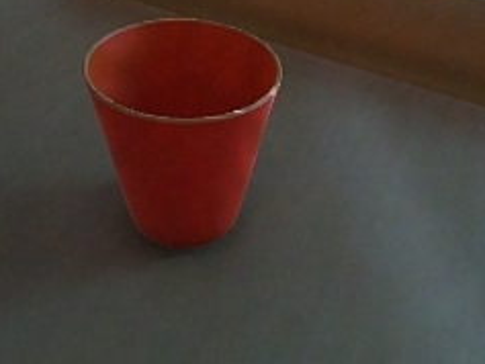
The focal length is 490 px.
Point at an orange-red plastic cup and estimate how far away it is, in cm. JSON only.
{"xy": [193, 158], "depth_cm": 17.7}
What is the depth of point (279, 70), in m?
0.19
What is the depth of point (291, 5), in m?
0.38
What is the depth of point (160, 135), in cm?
16.8
